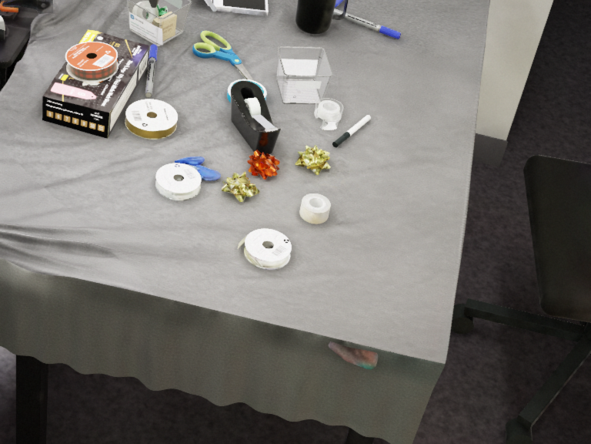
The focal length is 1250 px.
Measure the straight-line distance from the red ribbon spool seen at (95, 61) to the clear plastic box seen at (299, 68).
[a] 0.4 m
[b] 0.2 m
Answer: [a] 0.4 m
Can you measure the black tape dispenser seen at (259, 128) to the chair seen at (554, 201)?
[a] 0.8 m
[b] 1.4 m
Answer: [a] 0.8 m
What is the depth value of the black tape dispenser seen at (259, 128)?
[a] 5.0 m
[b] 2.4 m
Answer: [b] 2.4 m
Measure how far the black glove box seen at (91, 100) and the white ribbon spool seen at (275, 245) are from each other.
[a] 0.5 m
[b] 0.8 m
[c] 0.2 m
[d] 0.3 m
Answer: [a] 0.5 m
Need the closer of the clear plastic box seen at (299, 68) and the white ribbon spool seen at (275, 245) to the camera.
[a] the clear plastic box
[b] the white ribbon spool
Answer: [b] the white ribbon spool
